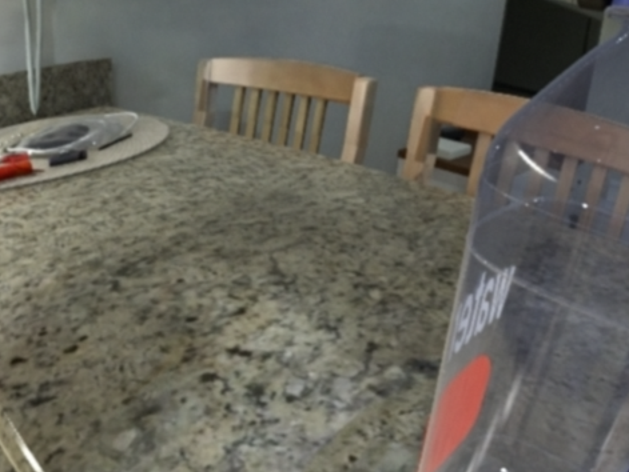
Between pixel x=318, y=311 and the chair at x=230, y=72, the one that lies farther from the camera is the chair at x=230, y=72.
Between pixel x=184, y=348 and the clear plastic bag at x=78, y=130, the one that lies farther from the camera is the clear plastic bag at x=78, y=130.
Between pixel x=333, y=346 and pixel x=258, y=464, the one that lies farther from the camera is pixel x=333, y=346.
